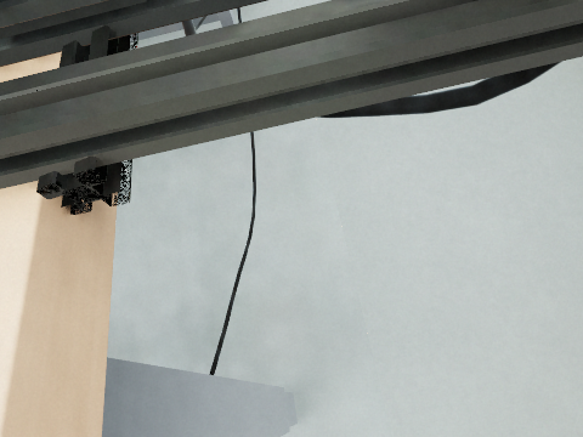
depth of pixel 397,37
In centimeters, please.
8.4
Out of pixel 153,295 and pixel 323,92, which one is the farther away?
pixel 153,295
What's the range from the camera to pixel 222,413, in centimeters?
36.0
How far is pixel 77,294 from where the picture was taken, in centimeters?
11.2
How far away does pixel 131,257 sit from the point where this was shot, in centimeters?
106.2
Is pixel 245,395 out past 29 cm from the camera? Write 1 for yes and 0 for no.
1
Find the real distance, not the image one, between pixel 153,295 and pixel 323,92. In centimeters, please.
101.1
